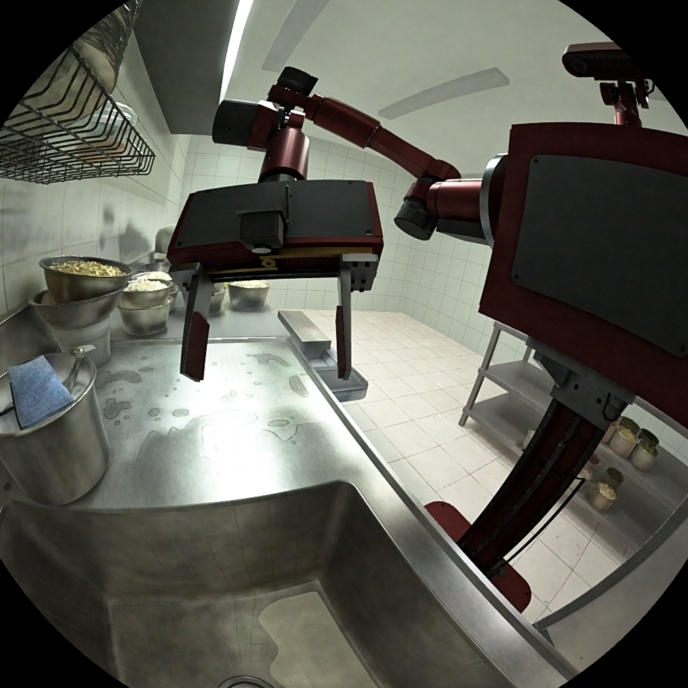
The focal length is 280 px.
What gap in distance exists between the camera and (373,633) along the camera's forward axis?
288 millimetres

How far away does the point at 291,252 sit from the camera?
178 millimetres

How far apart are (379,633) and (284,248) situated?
0.550m

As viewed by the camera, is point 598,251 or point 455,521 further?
point 455,521

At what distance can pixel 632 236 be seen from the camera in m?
0.147

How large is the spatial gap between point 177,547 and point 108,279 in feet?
1.591

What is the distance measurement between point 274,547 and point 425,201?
26.51 inches

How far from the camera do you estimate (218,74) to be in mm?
767

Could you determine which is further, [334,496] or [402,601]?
[334,496]

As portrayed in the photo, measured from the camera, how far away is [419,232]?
1.696 ft

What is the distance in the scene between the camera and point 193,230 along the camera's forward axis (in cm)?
17.8

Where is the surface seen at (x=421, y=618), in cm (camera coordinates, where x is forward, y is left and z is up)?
(20.4, -9.1, -32.1)

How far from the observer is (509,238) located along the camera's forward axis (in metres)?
0.284

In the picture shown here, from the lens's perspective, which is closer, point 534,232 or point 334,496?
point 534,232

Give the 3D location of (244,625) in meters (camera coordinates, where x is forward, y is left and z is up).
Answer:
(0.319, 0.193, -0.549)

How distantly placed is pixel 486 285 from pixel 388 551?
0.356m

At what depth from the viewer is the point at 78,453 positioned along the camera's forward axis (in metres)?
0.199

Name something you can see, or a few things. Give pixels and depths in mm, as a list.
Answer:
- dark metal bowl [87, 312]: 374 mm
- blue sponge [37, 400]: 181 mm
- black wire rack [147, 146]: 341 mm
